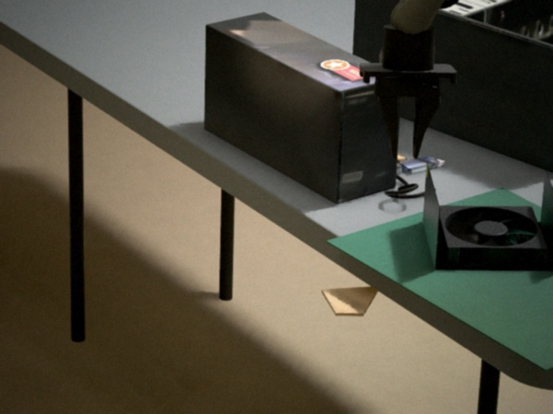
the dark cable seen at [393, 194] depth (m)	2.59
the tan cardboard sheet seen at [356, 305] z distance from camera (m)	2.44
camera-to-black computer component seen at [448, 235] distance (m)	2.46
